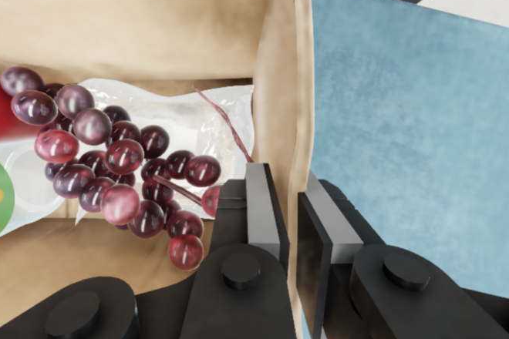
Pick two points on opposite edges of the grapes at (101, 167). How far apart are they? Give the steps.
True span ≈ 5.5 cm
Edges: (79, 203), (131, 119)
Apparent span = √((131 − 79)² + (203 − 119)²) = 99 px
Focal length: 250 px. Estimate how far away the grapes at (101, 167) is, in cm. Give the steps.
Distance from the camera = focal length × true span ÷ apparent span = 250 × 5.5 ÷ 99 = 13.9 cm
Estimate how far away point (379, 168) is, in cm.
25.9
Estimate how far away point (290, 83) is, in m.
0.065
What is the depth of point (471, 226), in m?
0.262
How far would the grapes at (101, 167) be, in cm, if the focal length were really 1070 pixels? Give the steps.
Distance from the camera = focal length × true span ÷ apparent span = 1070 × 5.5 ÷ 99 = 59.4 cm
